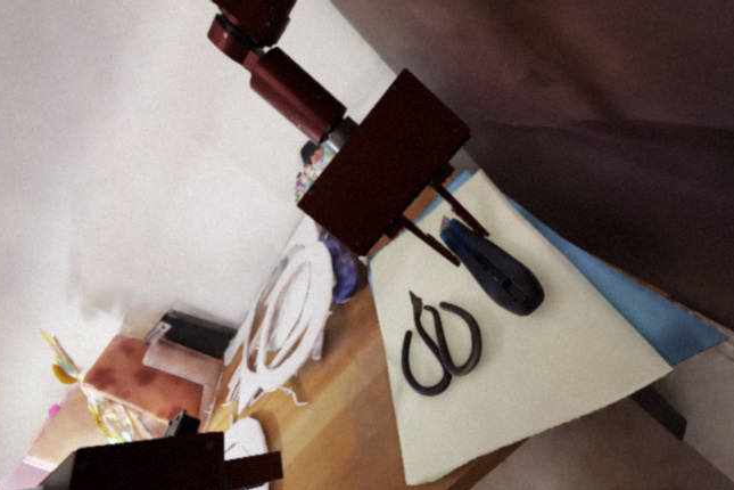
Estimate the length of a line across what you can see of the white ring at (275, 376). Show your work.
Physical span ≈ 26.0 cm
Edge pixels: (271, 391), (321, 241)
Apparent span = √((321 - 271)² + (391 - 241)²) = 158 px
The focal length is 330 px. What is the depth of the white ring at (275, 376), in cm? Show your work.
Distance from the camera = focal length · physical span / apparent span = 330 · 26.0 / 158 = 54.3 cm
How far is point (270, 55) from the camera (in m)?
0.29
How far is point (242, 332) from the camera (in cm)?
81.0
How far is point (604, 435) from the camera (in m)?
0.78
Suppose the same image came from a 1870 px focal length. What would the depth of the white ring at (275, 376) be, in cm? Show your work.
Distance from the camera = focal length · physical span / apparent span = 1870 · 26.0 / 158 = 307.7 cm
